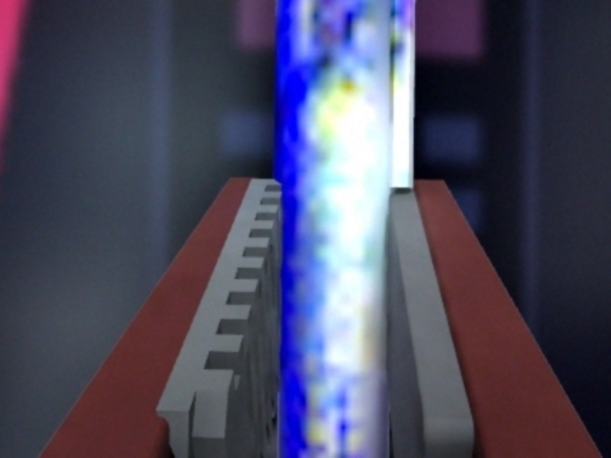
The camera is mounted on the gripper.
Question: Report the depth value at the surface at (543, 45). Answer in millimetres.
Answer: 89 mm.

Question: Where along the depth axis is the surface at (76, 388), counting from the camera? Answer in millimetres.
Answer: 82 mm.

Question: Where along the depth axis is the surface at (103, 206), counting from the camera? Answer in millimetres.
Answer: 82 mm.

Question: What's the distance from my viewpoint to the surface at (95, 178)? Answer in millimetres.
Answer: 82 mm.

